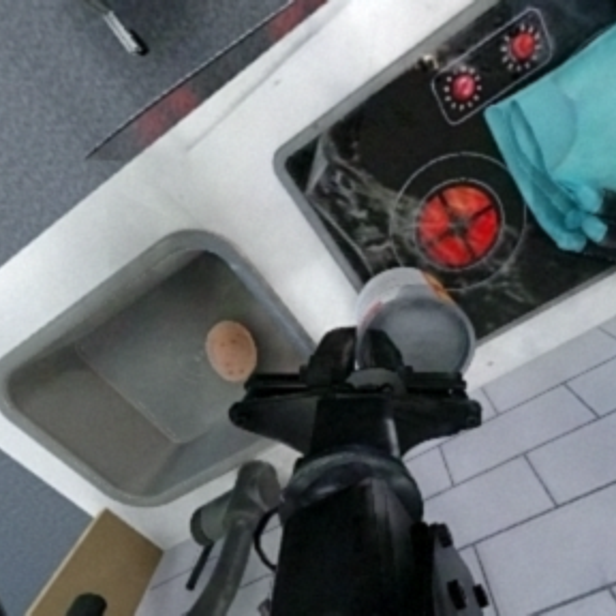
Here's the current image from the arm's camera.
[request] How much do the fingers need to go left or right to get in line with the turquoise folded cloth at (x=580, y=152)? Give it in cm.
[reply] Approximately 12.9 centimetres to the right.
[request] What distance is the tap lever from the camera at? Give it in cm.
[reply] 28.3 centimetres from the camera.
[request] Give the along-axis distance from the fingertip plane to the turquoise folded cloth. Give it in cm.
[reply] 4.3 centimetres ahead.
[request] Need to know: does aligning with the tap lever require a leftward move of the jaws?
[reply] yes
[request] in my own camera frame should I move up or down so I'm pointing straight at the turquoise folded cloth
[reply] I'd say up.
